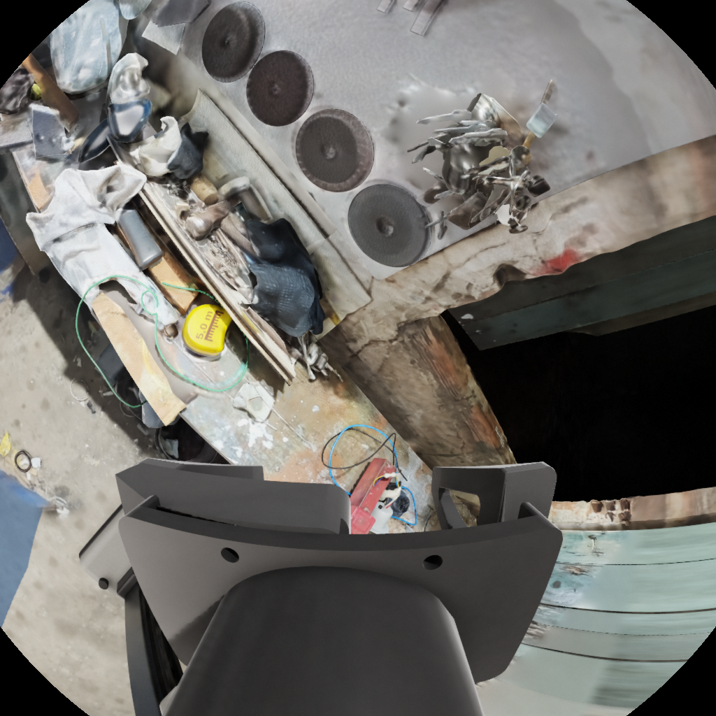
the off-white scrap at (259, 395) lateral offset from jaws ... left by 0.152m
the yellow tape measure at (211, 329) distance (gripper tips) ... 0.350m
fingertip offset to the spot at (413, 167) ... right by 0.066m / up by 0.265m / forward by 0.146m
